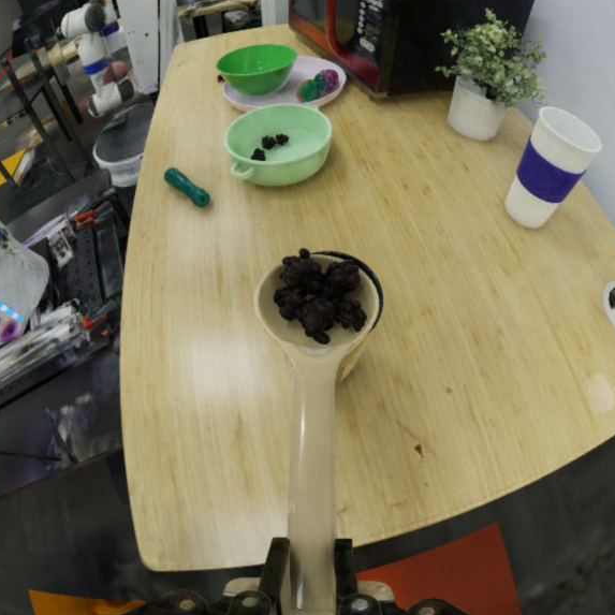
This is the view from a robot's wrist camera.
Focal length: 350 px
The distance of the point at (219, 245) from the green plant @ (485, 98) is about 18.9 inches.
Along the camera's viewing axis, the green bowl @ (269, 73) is 20.9 inches out.
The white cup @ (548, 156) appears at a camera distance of 12.5 inches.
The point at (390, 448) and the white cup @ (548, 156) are 14.6 inches apart.
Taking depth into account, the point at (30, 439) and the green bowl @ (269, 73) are 28.1 inches apart.
